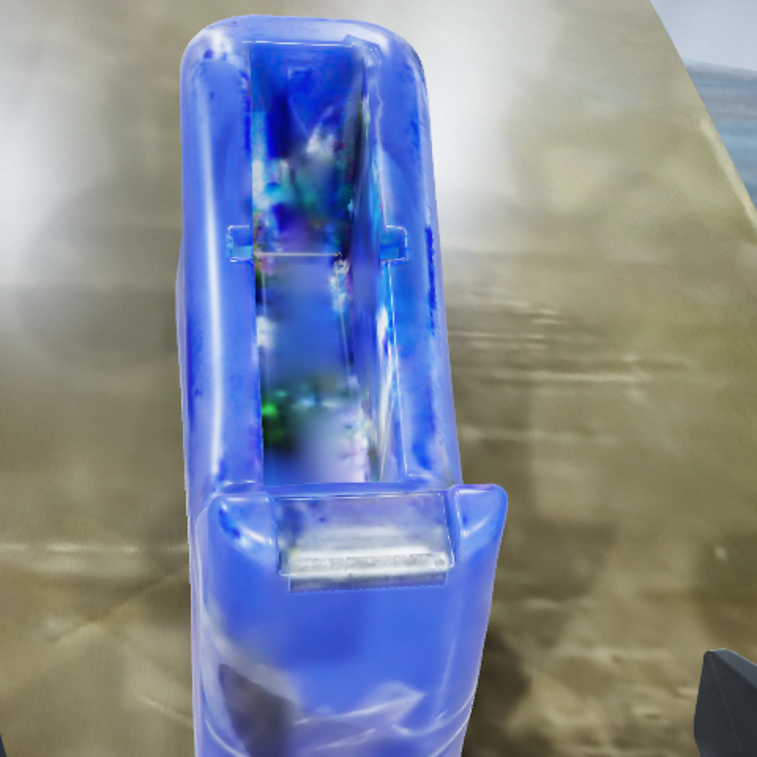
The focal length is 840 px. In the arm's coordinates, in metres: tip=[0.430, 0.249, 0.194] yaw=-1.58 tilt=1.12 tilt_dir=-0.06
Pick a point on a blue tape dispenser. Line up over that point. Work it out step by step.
Blue tape dispenser: at (300, 535)
Going straight down, the gripper lands: below the picture
Gap right in the picture ≈ -0.006 m
Gap up in the picture ≈ 0.034 m
Picture right, in the arm's axes = (cos(yaw), sin(yaw)) = (cos(-1.58), sin(-1.58)) = (-0.009, -1.000)
Picture up, in the arm's axes = (-sin(yaw), cos(yaw)) = (1.000, -0.009)
Move = gap right × picture right + gap up × picture up = -0.006 × (-0.009, -1.000) + 0.034 × (1.000, -0.009) = (0.034, 0.006) m
New position = tip + move = (0.430, 0.249) + (0.034, 0.006) = (0.464, 0.255) m
Distance to move = √(0.034² + 0.006²) = 0.035 m
Lined up before moving (within 0.02 m)? 0.035 ≥ 0.02, so no
